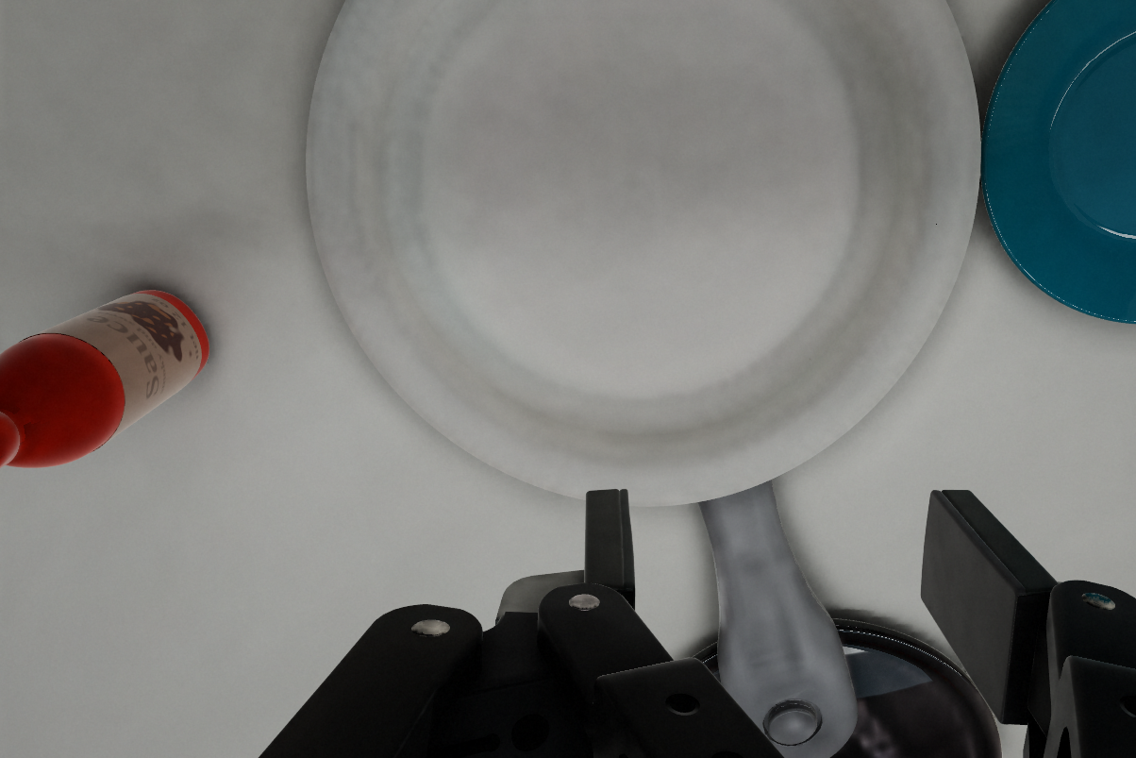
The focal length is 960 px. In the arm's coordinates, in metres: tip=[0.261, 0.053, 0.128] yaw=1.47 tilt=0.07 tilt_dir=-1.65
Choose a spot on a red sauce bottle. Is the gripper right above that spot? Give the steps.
Red sauce bottle: pixel (91, 402)
Where the gripper would land: (737, 349)
Error right in the picture: about -0.157 m
Error up in the picture: about 0.002 m
Picture right, in the arm's axes = (cos(yaw), sin(yaw)) = (cos(1.47), sin(1.47)) = (0.101, 0.995)
Picture up, in the arm's axes = (-sin(yaw), cos(yaw)) = (-0.995, 0.101)
Move = error right * picture right + error up * picture up = -0.157 * (0.101, 0.995) + 0.002 * (-0.995, 0.101) = (-0.018, -0.156) m
Goal = tip + move = (0.261, 0.053) + (-0.018, -0.156) = (0.243, -0.103) m
Distance to move = sqrt((-0.018)^2 + (-0.156)^2) = 0.157 m
Lined up (within 0.02 m)? 0.157 >= 0.02, so no
